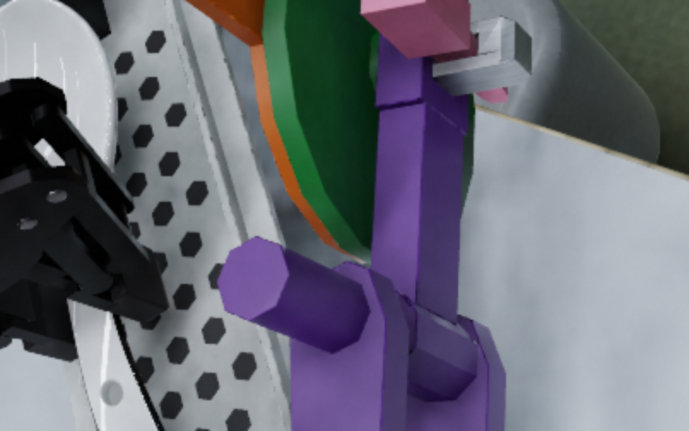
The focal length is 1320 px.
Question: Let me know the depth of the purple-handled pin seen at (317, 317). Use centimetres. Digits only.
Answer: 24.6

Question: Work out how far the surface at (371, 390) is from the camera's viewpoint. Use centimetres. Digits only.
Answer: 25.5

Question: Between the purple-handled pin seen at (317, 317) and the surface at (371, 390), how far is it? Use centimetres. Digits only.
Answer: 2.0

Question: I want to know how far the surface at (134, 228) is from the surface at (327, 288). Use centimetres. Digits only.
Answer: 12.7

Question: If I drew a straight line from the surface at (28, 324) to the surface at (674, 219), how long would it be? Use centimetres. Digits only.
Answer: 16.6

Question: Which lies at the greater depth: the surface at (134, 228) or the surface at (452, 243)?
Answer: surface at (134, 228)

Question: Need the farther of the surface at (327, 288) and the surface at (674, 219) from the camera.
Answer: surface at (674, 219)

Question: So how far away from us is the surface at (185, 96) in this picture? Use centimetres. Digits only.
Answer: 36.5

